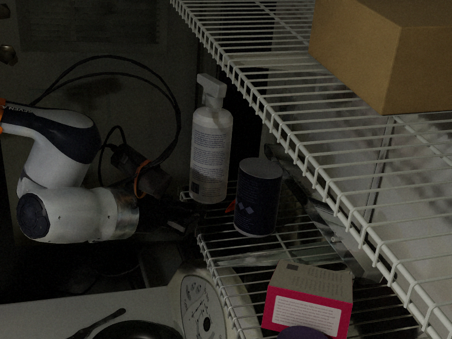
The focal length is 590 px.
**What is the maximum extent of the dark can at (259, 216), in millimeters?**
~151 millimeters

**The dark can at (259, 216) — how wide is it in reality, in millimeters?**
~83 millimeters

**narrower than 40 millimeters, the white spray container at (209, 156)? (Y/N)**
N

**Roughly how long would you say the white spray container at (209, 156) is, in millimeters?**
~260 millimeters

